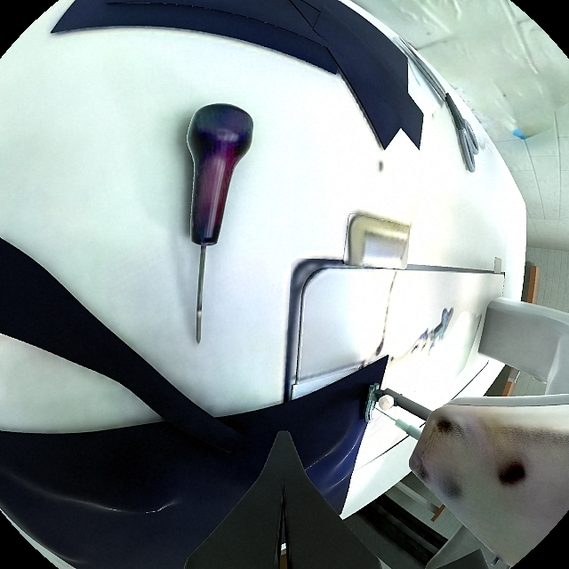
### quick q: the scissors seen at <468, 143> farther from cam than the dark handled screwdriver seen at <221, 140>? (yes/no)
yes

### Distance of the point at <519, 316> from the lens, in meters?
About 0.239 m from the camera.

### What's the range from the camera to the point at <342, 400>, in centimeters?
About 14.2 cm.

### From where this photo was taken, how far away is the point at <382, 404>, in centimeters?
It's roughly 12.9 cm from the lens.

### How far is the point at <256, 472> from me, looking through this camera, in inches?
It's about 4.0 in away.

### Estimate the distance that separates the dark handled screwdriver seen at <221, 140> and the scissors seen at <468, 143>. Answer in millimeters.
It's about 284 mm.

